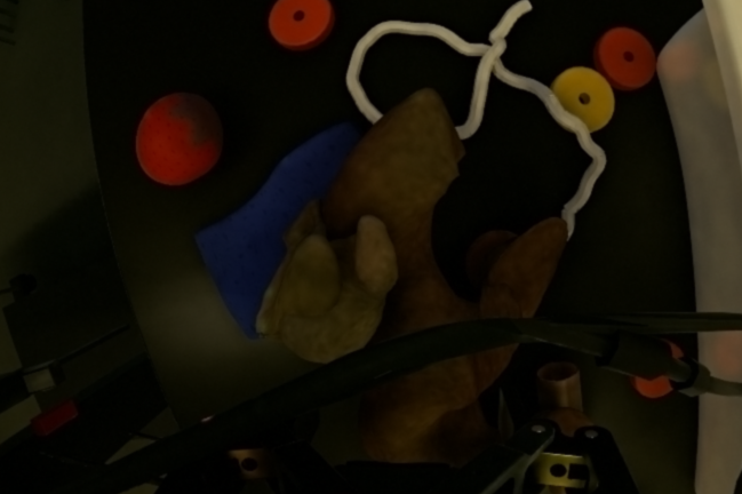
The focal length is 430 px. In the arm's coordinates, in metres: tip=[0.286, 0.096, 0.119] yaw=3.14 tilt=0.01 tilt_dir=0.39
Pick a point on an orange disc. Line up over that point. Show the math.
Orange disc: pixel (280, 17)
Going straight down, the gripper lands at: (411, 373)
Error right in the image: about -0.069 m
Error up in the image: about 0.193 m
Image right, in the arm's axes = (cos(yaw), sin(yaw)) = (cos(3.14), sin(3.14)) = (-1.000, 0.002)
Image up, in the arm's axes = (-sin(yaw), cos(yaw)) = (-0.002, -1.000)
Move = error right * image right + error up * image up = -0.069 * (-1.000, 0.002) + 0.193 * (-0.002, -1.000) = (0.069, -0.193) m
Target = tip + move = (0.286, 0.096) + (0.069, -0.193) = (0.355, -0.097) m
Length of the move = sqrt(0.069^2 + (-0.193)^2) = 0.205 m
Already lined up (within 0.02 m)? 0.205 >= 0.02, so no
